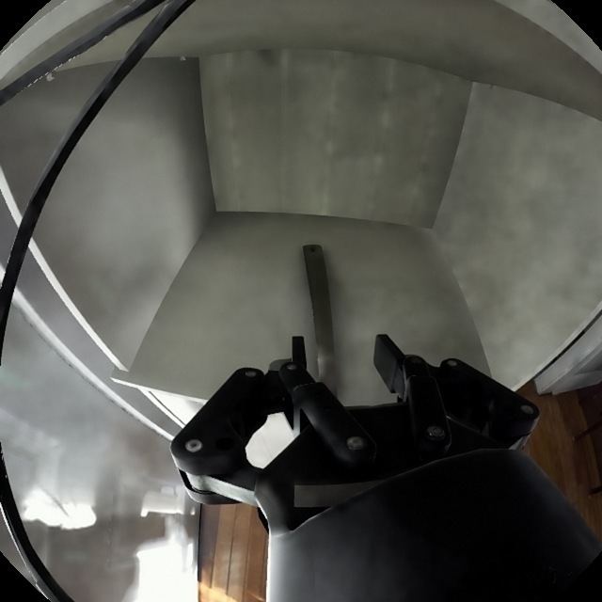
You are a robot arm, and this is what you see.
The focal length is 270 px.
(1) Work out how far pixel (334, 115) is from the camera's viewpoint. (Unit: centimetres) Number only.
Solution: 28.0
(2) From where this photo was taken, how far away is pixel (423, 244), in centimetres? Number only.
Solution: 35.5
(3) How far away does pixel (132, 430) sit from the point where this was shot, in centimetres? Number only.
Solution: 43.2
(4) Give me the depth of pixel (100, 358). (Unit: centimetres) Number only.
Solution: 33.9
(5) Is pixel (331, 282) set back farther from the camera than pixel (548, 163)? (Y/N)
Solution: Y
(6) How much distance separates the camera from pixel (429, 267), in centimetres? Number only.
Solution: 31.9
